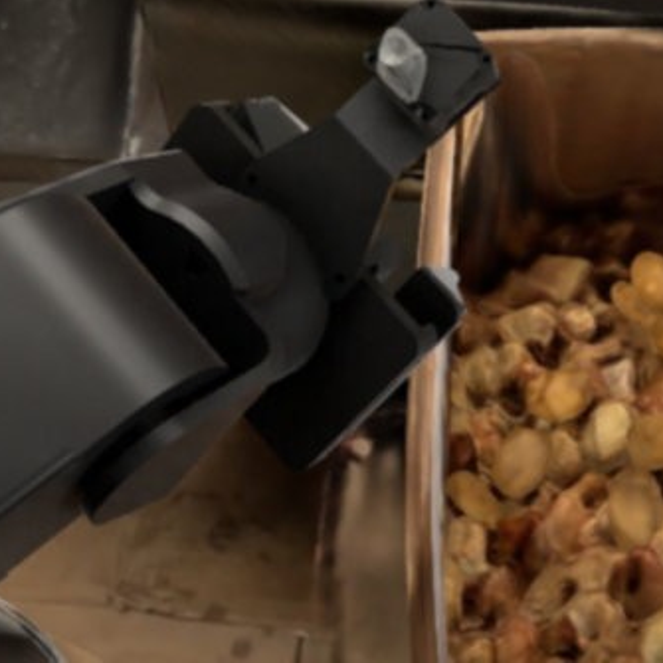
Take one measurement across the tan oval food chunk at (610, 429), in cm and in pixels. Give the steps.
Actual span ≈ 3.2 cm
Edge pixels: (599, 464), (619, 401)
Apparent span = √((619 − 599)² + (464 − 401)²) = 66 px
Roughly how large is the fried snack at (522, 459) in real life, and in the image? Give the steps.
Actual span ≈ 3.4 cm
Edge pixels: (505, 494), (537, 431)
Apparent span = √((537 − 505)² + (494 − 431)²) = 71 px
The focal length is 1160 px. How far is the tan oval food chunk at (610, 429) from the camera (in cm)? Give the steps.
Depth = focal length × actual span ÷ apparent span = 1160 × 3.2 ÷ 66 = 56.2 cm
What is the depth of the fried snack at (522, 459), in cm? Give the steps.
Depth = focal length × actual span ÷ apparent span = 1160 × 3.4 ÷ 71 = 55.5 cm
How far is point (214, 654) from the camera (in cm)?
87.1
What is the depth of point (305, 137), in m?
0.328
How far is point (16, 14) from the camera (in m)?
0.727
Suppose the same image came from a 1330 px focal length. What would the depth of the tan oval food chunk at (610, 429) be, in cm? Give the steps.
Depth = focal length × actual span ÷ apparent span = 1330 × 3.2 ÷ 66 = 64.5 cm
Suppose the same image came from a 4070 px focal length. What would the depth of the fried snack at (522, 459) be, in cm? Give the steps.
Depth = focal length × actual span ÷ apparent span = 4070 × 3.4 ÷ 71 = 194.9 cm
